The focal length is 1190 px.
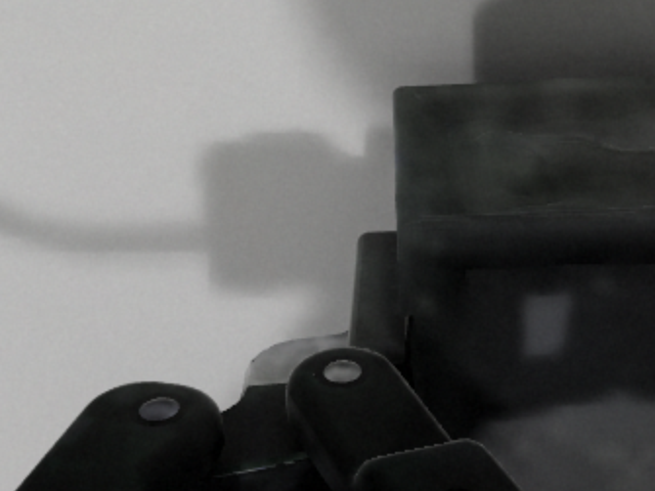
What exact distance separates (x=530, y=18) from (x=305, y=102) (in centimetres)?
4.1

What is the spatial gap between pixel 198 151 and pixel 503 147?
6.8 cm

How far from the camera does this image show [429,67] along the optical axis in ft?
0.664

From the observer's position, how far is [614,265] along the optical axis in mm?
140

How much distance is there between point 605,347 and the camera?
0.142 meters

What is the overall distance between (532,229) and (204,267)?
0.098m

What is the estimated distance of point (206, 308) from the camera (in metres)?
0.224

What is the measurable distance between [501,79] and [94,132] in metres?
0.072

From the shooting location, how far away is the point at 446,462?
102mm

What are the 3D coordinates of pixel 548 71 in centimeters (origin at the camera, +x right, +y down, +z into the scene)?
(3.8, -3.0, 20.2)

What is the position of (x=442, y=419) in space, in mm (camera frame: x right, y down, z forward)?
(14, 21, 147)

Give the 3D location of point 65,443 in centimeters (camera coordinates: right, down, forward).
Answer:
(-2.5, 1.9, 11.6)

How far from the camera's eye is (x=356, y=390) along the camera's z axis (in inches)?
4.78

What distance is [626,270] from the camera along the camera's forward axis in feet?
0.458

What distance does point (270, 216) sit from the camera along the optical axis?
0.707 feet

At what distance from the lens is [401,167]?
152 mm

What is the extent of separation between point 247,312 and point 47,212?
0.133 ft
